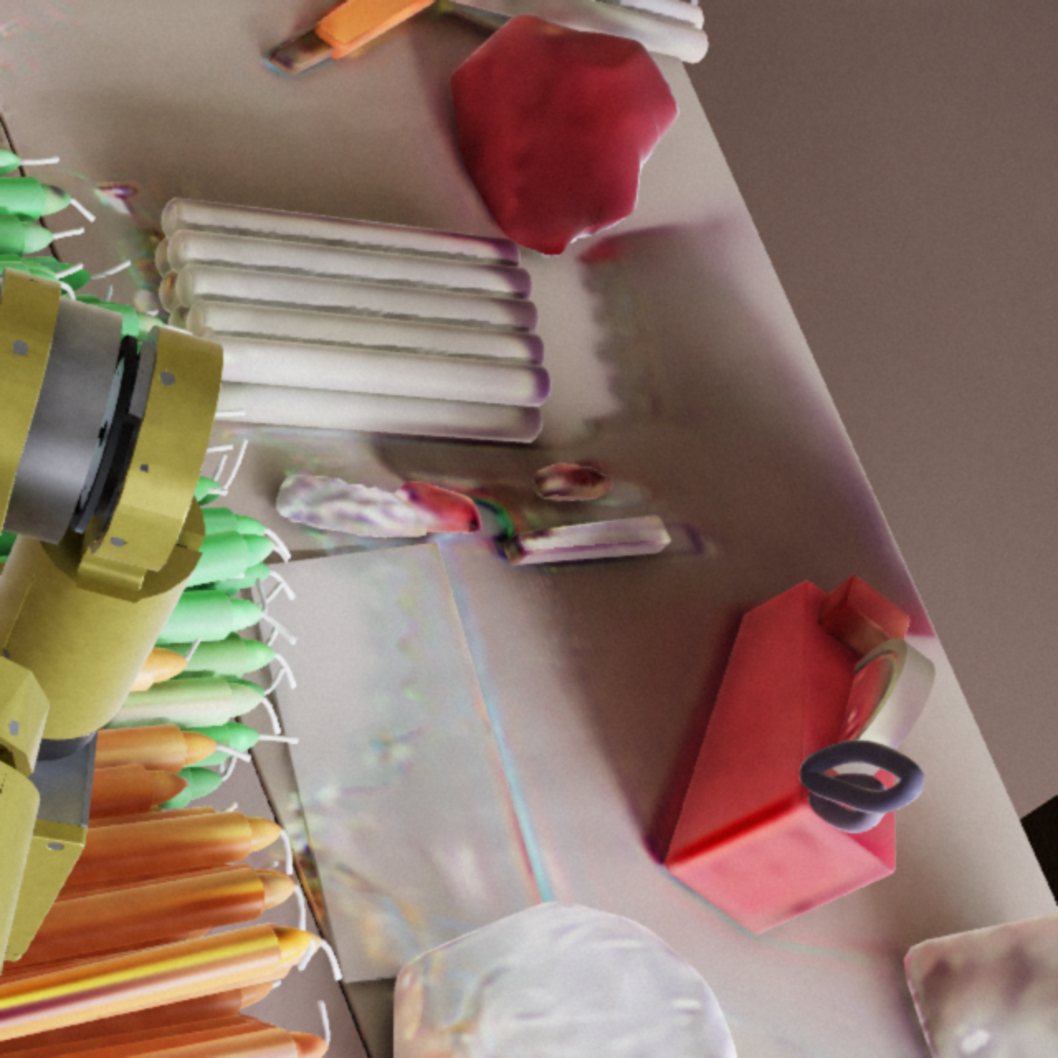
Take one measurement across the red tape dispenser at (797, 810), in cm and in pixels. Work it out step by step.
Physical span ≈ 20.7 cm
Endpoints: (758, 933), (869, 585)
Span in the image = sqrt((869 - 758)^2 + (933 - 585)^2) = 365 px
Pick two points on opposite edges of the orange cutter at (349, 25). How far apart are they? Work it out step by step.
Physical span ≈ 2.8 cm
Endpoints: (338, 6), (361, 45)
Span in the image = sqrt((361 - 338)^2 + (45 - 6)^2) = 45 px
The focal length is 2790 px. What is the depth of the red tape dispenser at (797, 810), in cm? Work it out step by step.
Distance from the camera = focal length * physical span / span in the image = 2790 * 20.7 / 365 = 158.2 cm
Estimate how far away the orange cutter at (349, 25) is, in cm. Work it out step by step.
Distance from the camera = focal length * physical span / span in the image = 2790 * 2.8 / 45 = 173.6 cm
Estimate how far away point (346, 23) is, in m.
1.703
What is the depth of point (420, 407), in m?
1.551
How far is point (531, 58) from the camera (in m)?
1.730
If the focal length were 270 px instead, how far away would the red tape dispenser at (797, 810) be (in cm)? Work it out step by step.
Distance from the camera = focal length * physical span / span in the image = 270 * 20.7 / 365 = 15.3 cm
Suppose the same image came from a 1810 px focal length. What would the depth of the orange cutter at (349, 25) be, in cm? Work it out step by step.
Distance from the camera = focal length * physical span / span in the image = 1810 * 2.8 / 45 = 112.6 cm
